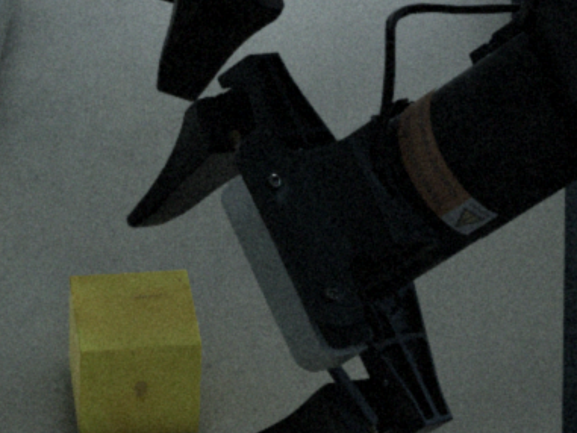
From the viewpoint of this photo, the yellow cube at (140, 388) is 1.31 m away.
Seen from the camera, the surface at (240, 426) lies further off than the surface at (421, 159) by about 0.36 m.
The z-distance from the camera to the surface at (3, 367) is 1.36 m.
